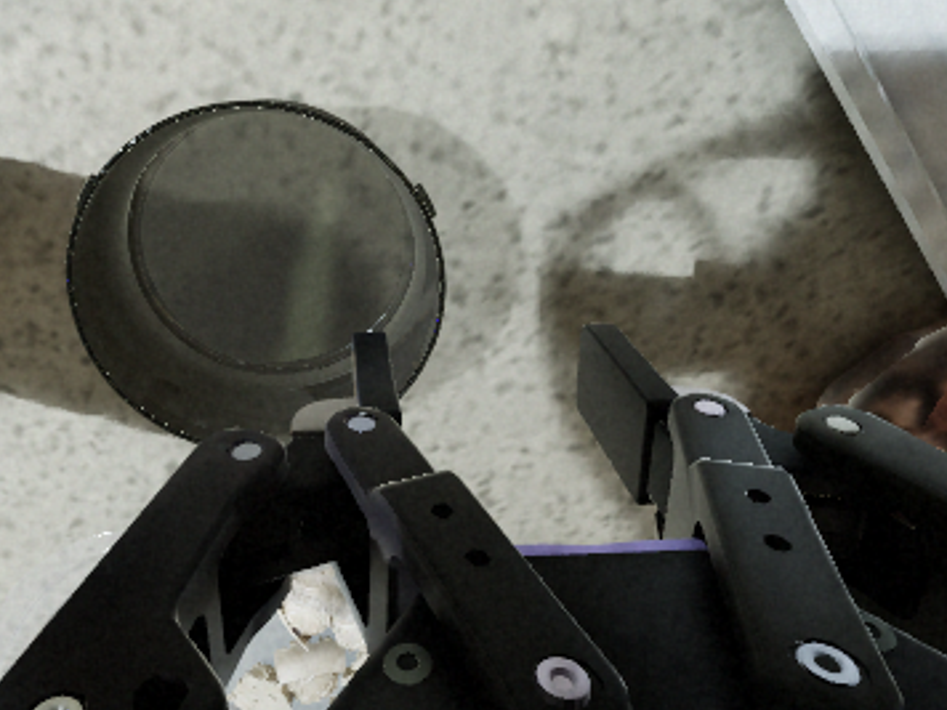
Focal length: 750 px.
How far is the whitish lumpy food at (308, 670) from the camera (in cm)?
30.4
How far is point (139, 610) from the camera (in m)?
0.084
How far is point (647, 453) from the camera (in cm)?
13.5
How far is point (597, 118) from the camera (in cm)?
24.9
